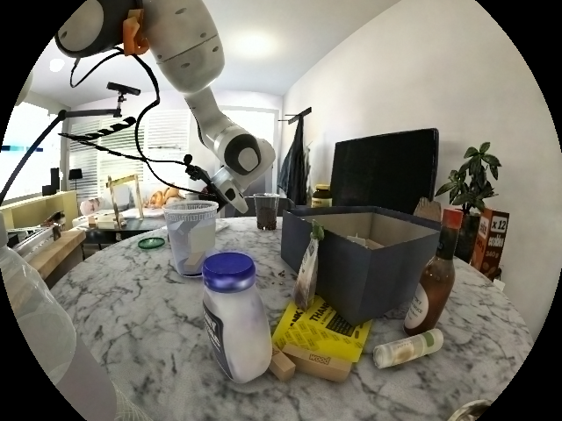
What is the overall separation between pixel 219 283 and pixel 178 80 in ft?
0.952

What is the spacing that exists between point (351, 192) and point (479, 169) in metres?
0.937

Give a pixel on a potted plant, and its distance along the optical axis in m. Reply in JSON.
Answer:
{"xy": [475, 200], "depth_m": 0.419}

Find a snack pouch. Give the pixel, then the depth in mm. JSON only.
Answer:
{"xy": [306, 284], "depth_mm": 263}

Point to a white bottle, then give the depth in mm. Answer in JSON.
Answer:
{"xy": [231, 324], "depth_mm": 122}

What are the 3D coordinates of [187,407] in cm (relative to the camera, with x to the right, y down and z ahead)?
(-8.7, 18.4, 10.2)

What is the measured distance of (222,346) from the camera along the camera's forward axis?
127mm

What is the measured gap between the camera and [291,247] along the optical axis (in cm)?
41.1

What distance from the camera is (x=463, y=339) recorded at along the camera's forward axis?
5.92 inches

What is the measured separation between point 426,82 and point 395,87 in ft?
0.899

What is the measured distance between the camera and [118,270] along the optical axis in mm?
318

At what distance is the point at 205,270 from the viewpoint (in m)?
0.128

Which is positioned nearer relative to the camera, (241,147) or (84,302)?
(84,302)

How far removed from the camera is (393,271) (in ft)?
0.757

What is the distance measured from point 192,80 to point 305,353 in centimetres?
38.5

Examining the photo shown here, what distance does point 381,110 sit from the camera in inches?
48.69

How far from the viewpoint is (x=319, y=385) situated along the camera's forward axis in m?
0.144

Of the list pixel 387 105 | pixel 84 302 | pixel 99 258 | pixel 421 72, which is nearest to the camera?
pixel 84 302

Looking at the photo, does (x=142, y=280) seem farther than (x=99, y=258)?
No

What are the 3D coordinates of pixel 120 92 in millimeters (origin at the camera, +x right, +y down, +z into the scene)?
(-669, -493, 524)

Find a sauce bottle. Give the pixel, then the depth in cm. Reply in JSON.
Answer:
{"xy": [429, 299], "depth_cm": 17.3}
